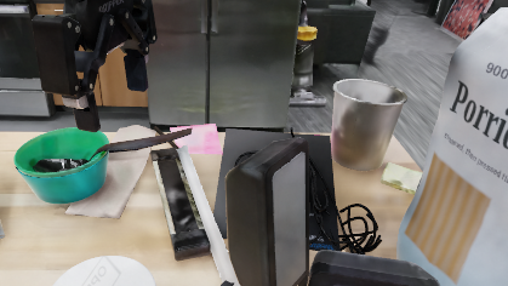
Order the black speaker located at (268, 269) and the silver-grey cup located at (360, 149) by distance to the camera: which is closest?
The black speaker
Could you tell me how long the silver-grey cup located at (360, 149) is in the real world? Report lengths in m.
0.132 meters
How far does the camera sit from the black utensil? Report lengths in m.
0.509 meters
